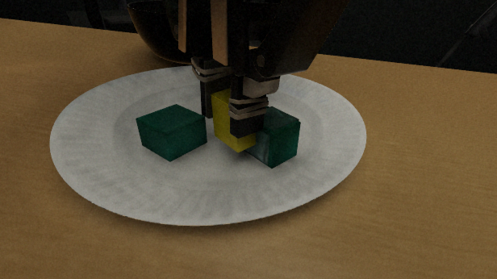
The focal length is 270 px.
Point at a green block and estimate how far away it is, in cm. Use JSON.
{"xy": [183, 127], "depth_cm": 17.8}
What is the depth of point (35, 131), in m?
0.206
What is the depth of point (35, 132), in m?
0.205
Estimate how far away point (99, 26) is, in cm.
82.8
